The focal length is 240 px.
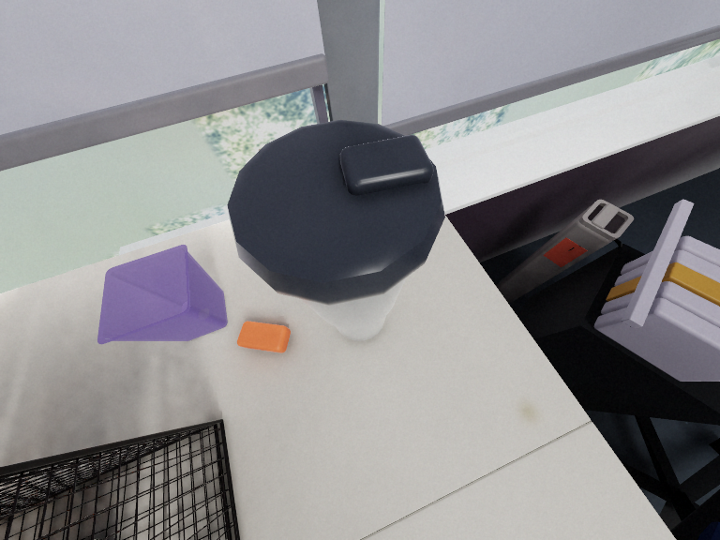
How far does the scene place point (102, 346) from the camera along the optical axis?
0.930 feet

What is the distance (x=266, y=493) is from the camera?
8.46 inches

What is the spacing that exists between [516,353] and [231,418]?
1.015 feet

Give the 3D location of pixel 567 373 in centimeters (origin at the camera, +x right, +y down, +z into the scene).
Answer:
(65.5, 32.7, 74.1)

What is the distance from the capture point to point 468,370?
251 millimetres

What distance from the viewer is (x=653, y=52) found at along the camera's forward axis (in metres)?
0.546

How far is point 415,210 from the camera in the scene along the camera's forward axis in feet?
0.290

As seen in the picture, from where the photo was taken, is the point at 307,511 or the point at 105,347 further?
the point at 105,347

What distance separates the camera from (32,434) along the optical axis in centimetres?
24.6

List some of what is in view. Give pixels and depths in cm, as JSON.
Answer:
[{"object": "purple container", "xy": [145, 292], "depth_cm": 25.8}, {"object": "small orange block", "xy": [255, 336], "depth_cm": 25.7}, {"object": "black wire rack", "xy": [68, 456], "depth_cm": 11.9}]

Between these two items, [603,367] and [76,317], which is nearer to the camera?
[76,317]

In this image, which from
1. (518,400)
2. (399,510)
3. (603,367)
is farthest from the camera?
(603,367)

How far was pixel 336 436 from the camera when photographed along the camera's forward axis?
0.759ft

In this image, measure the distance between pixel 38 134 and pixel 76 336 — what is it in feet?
0.830

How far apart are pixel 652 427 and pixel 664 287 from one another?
686 mm

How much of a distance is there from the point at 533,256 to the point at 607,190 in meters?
0.525

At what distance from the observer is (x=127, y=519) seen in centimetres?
21.0

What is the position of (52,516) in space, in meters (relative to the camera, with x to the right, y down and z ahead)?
(-0.281, 0.224, 0.214)
